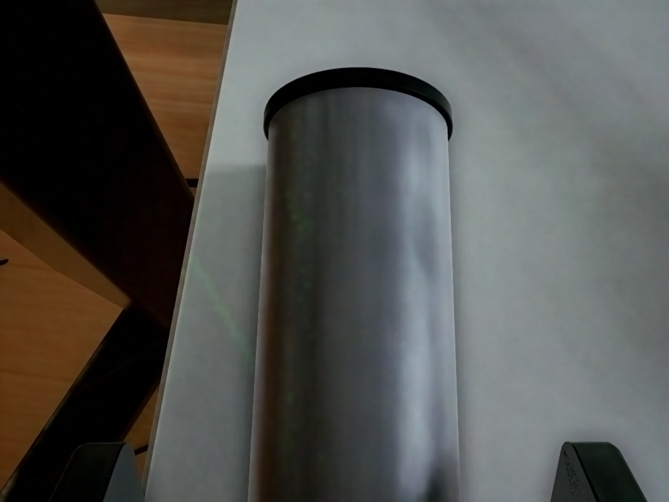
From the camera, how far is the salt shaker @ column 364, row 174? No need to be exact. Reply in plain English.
The salt shaker @ column 364, row 174 sits 10 centimetres from the camera.
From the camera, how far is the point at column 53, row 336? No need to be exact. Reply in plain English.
The point at column 53, row 336 sits 87 centimetres from the camera.
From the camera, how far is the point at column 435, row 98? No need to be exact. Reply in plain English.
The point at column 435, row 98 sits 11 centimetres from the camera.
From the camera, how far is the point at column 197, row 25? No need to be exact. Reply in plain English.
The point at column 197, row 25 sits 102 centimetres from the camera.
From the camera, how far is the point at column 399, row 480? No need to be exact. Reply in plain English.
The point at column 399, row 480 sits 9 centimetres from the camera.
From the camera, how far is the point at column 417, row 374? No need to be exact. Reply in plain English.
The point at column 417, row 374 sits 9 centimetres from the camera.
